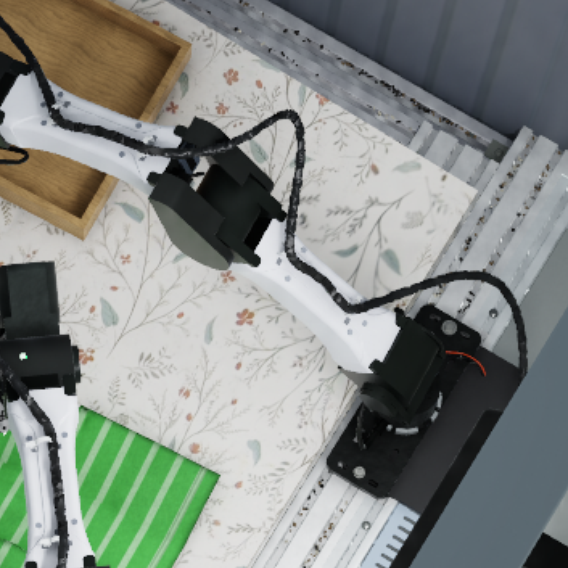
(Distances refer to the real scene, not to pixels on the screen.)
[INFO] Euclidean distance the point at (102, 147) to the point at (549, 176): 58 cm
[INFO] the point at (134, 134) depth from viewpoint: 355 cm
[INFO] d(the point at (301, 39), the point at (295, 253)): 48 cm
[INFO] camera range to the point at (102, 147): 355 cm
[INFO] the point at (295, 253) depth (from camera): 359 cm
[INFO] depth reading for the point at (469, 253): 390 cm
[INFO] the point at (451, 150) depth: 394 cm
